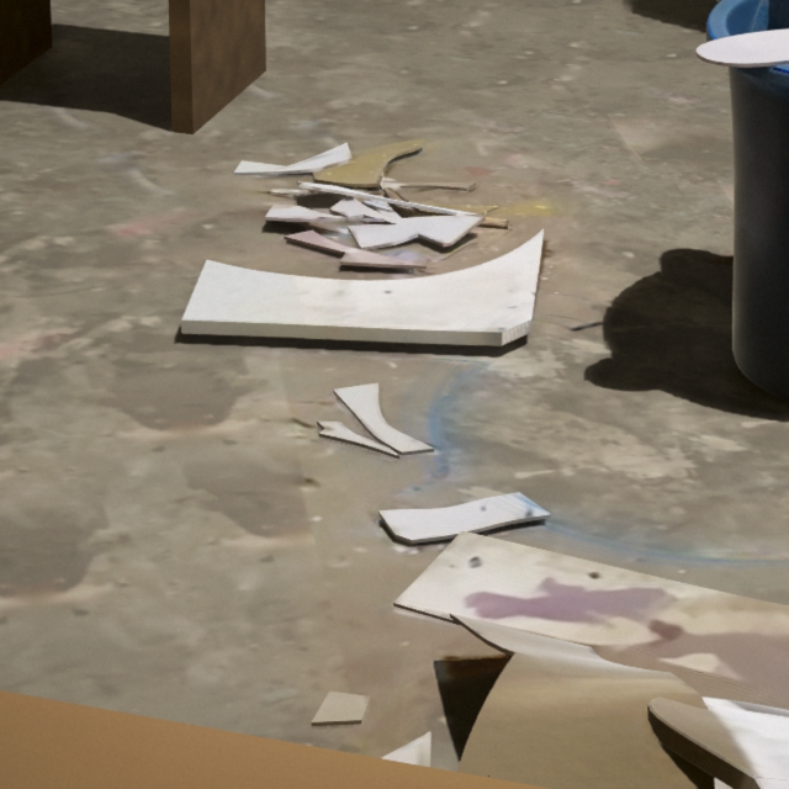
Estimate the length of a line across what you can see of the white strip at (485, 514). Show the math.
Real span ≈ 11.5 cm
Edges: (388, 528), (542, 507)
Span in the image = sqrt((542 - 388)^2 + (528 - 507)^2) = 155 px
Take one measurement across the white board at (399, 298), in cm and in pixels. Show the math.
Real span ≈ 29.8 cm
Edges: (182, 318), (537, 286)
Span in the image = sqrt((537 - 182)^2 + (318 - 286)^2) = 356 px
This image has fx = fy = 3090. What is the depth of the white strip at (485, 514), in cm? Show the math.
Distance from the camera = focal length * real span / span in the image = 3090 * 11.5 / 155 = 229.3 cm
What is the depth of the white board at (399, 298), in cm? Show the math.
Distance from the camera = focal length * real span / span in the image = 3090 * 29.8 / 356 = 258.7 cm
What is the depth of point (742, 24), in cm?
245.7
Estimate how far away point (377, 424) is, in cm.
238.2
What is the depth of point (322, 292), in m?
2.565
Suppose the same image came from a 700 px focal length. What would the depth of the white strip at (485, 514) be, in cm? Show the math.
Distance from the camera = focal length * real span / span in the image = 700 * 11.5 / 155 = 51.9 cm
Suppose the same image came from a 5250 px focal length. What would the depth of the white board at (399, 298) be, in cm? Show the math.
Distance from the camera = focal length * real span / span in the image = 5250 * 29.8 / 356 = 439.5 cm
